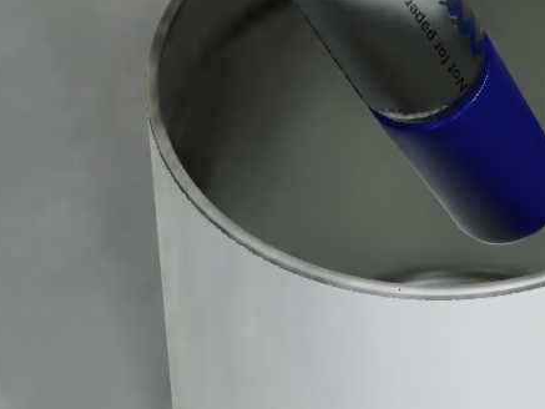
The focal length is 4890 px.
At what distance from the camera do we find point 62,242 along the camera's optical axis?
0.789 meters

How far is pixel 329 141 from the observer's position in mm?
738

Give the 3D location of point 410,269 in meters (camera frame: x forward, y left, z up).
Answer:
(0.764, -0.022, -0.010)

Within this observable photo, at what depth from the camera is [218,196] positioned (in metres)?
0.723

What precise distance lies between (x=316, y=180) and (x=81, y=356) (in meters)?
0.055

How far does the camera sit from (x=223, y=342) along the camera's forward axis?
0.679 metres

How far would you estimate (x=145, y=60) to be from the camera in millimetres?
816

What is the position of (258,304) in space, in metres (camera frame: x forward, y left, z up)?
(0.666, 0.002, -0.014)

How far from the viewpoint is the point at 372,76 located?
0.656m

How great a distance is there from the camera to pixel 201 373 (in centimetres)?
69.2

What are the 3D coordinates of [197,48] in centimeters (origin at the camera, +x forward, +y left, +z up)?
(70.1, 1.1, 2.2)

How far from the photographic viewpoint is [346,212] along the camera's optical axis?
751 mm

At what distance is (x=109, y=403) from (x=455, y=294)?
0.418 ft

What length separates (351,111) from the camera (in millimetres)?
736
